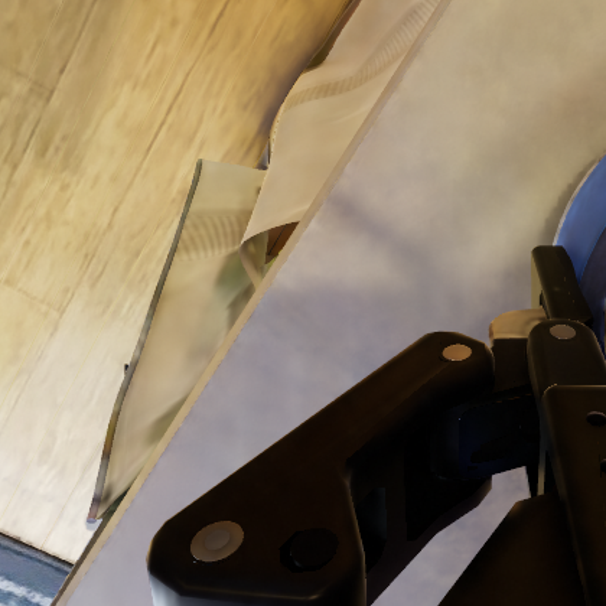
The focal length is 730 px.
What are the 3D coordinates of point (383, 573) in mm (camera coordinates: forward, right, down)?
(112, 13, 37)

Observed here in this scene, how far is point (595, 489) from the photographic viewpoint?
0.269 ft

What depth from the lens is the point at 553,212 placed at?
7.21 inches

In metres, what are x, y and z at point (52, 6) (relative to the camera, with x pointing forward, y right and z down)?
(0.941, -0.304, -0.374)

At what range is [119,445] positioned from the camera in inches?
25.85

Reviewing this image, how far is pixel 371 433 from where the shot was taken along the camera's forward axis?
102 millimetres

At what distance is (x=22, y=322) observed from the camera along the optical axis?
1157 millimetres

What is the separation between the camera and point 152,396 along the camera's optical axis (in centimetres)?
67.3

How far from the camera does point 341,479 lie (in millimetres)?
95

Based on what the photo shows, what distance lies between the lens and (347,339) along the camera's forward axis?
0.211 metres

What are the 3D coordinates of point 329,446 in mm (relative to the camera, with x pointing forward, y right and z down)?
(101, 4, 18)

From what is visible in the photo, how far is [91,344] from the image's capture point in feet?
3.787
